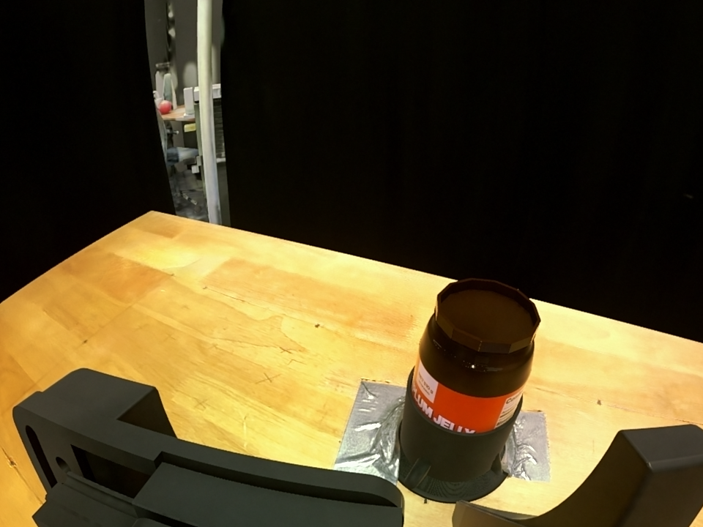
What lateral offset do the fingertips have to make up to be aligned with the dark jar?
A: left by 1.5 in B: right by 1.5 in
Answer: B
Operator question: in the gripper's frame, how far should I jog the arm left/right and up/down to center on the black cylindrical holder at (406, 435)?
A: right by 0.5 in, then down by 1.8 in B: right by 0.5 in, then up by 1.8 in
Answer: A
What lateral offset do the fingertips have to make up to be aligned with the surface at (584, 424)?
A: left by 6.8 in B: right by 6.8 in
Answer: B
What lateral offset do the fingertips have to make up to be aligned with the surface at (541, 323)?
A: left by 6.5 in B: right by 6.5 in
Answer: B
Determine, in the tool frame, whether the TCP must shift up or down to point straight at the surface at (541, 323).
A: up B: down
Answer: B
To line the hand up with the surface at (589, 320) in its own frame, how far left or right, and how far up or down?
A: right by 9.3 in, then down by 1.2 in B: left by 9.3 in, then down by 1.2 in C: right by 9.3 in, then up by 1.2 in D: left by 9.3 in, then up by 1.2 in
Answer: A
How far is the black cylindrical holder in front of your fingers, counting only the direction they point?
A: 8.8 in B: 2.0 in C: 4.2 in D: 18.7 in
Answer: C
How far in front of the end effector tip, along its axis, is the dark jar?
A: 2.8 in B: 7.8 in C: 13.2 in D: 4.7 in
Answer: A
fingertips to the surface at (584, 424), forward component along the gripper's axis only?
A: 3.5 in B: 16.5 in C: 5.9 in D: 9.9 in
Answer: C
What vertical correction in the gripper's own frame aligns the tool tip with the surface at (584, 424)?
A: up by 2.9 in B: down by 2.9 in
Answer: B
